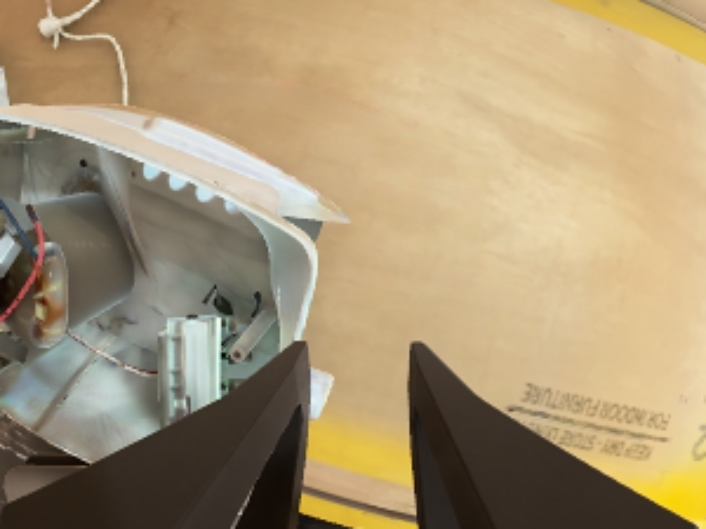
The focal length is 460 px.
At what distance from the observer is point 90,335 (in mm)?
271

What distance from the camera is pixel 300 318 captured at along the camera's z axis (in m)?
0.15

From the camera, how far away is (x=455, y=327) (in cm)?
27.9

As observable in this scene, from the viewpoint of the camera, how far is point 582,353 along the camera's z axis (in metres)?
0.27

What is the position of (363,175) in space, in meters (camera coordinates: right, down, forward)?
(0.007, -0.058, 0.295)

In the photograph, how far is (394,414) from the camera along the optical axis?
273 mm

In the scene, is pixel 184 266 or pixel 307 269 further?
pixel 184 266

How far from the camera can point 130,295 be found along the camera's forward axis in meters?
0.26

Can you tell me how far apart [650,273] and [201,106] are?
34.5 cm

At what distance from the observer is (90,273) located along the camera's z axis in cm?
21.0

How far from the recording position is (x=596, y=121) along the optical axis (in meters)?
0.29

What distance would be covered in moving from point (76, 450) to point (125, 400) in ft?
0.15

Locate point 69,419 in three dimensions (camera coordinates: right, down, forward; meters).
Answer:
(-0.155, 0.087, 0.209)

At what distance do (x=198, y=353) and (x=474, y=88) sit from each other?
0.820ft

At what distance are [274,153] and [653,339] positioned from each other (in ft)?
0.96

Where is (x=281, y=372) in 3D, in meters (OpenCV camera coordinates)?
(-0.013, 0.019, 0.080)

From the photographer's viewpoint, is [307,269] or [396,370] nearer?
[307,269]

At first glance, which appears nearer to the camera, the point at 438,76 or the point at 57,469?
the point at 438,76

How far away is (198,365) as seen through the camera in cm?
19.9

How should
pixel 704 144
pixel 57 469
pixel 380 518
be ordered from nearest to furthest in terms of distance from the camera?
pixel 380 518, pixel 704 144, pixel 57 469

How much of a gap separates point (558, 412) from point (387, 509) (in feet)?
0.41

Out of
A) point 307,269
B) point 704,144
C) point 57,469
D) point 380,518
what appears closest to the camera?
point 307,269

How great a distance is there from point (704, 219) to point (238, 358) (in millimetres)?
341
